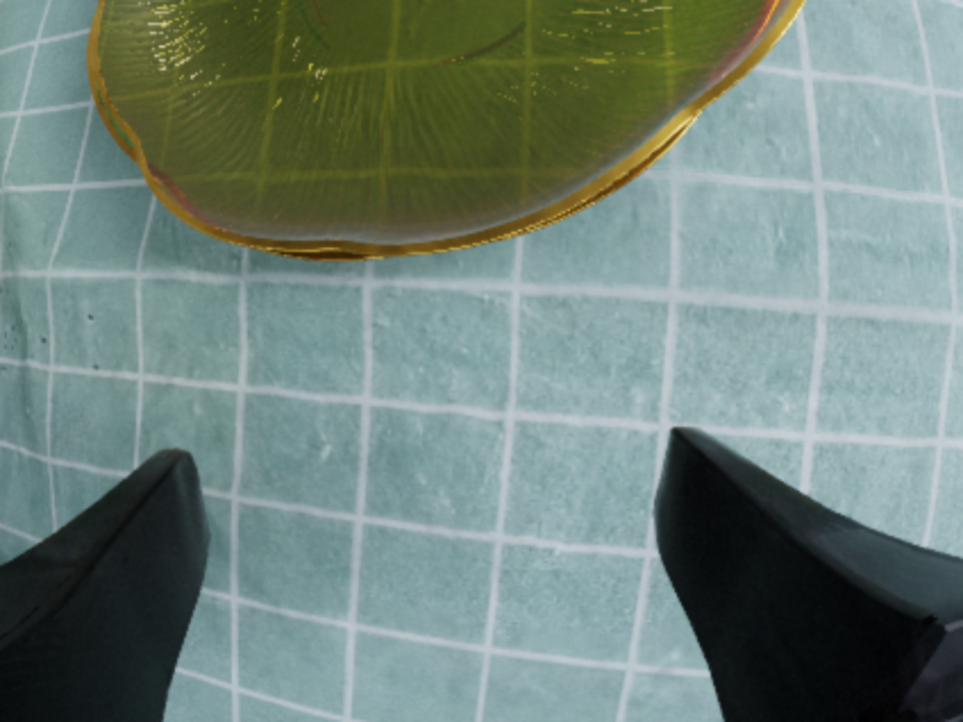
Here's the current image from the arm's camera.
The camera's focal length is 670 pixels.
How far must I push the gripper forward so the fingertips line up with point <28, 71>? Answer in a sentence.

In the pointing direction, the distance still to close between the jaws and point <28, 71> is 21.1 cm.

need the TCP aimed at point <28, 71>, camera frame up or down? Answer in a sentence.

To face point <28, 71> head-on, the arm should shift in its camera frame up.

Based on this wrist cam shot, is point <28, 71> left of where the TCP is now?

yes

